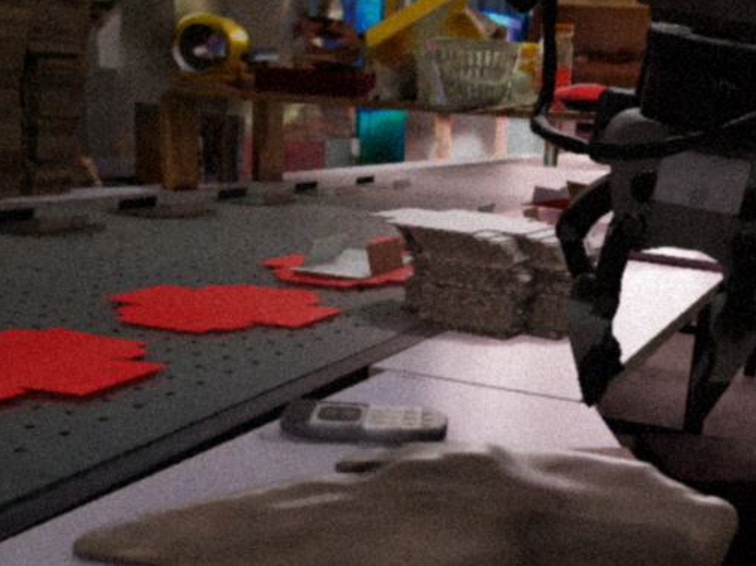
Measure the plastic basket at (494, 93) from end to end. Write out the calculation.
Real size ≈ 9.6 cm
Endpoints: (474, 105), (478, 39)
Size in pixels = √((478 − 474)² + (105 − 39)²) = 66 px
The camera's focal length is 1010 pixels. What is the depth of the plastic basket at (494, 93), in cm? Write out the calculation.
Distance from the camera = focal length × real size / size in pixels = 1010 × 9.6 / 66 = 146.9 cm
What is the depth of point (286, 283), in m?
1.035
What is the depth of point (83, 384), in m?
0.626
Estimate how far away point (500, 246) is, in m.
0.812
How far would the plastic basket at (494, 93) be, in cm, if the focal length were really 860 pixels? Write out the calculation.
Distance from the camera = focal length × real size / size in pixels = 860 × 9.6 / 66 = 125.1 cm
